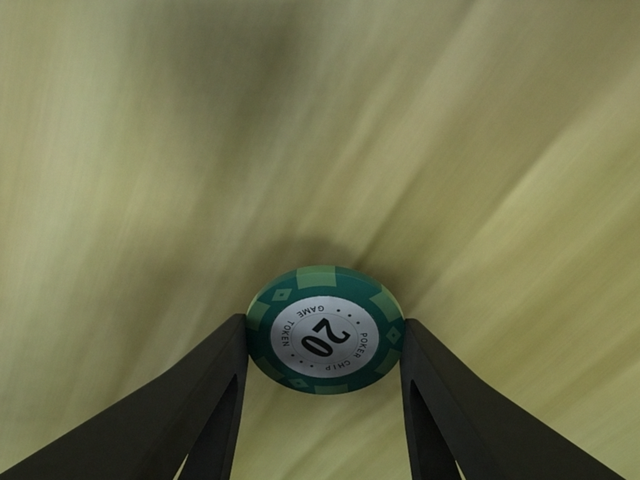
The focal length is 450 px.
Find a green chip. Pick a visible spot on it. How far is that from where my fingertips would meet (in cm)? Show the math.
Where the fingertips would meet: pixel (324, 334), depth ≈ 11.4 cm
Green chip: pixel (335, 335), depth ≈ 11.0 cm
Ahead = object depth - fingertip depth = 11.0 - 11.4 = -0.4 cm
Right of the fingertips ≈ 0.3 cm
Down from the fingertips ≈ -0.1 cm
Total distance = sqrt(ahead^2 + right^2 + down^2) = sqrt((-0.4)^2 + 0.3^2 + (-0.1)^2) = 0.5 cm
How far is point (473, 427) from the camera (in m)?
0.063
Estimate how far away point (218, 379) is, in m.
0.085
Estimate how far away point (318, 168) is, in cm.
12.0
